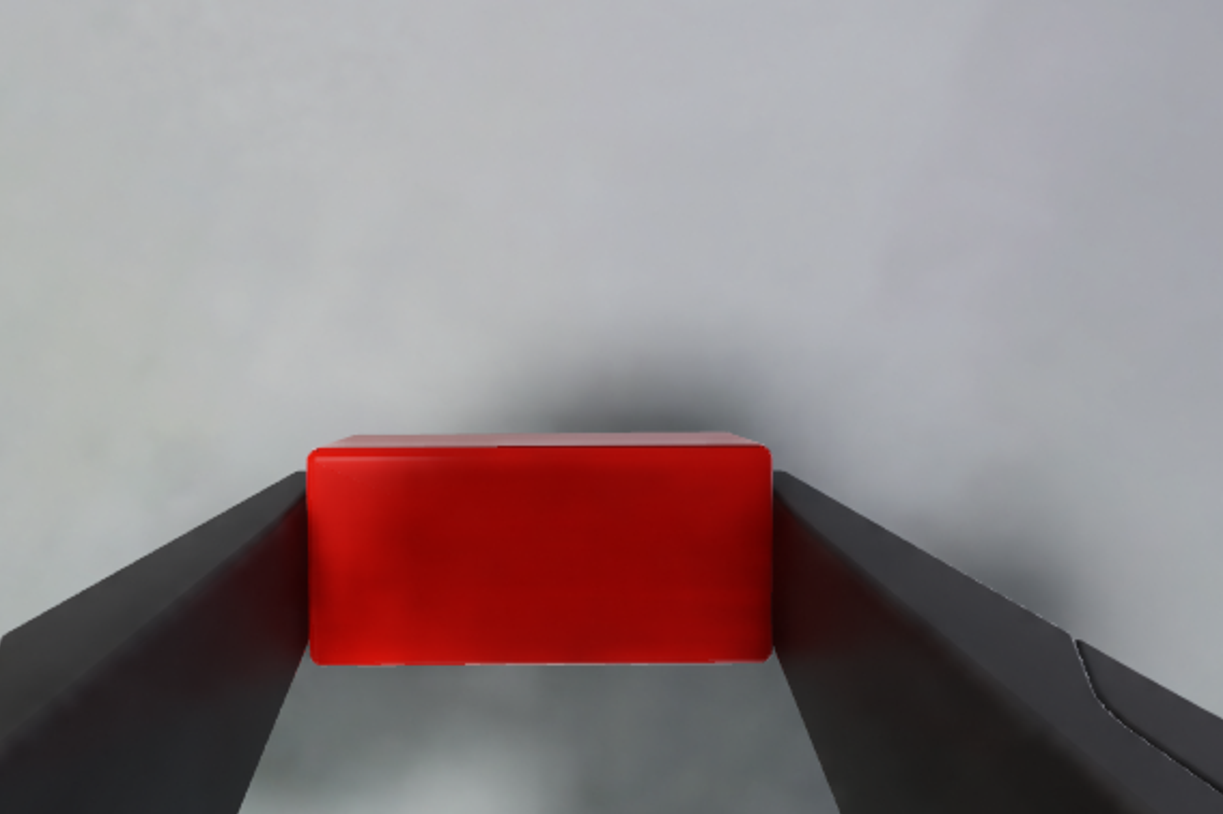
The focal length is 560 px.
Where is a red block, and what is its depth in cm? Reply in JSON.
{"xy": [582, 539], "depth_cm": 6.6}
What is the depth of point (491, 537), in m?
0.066
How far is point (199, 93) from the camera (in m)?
0.121
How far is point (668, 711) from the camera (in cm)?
12.4
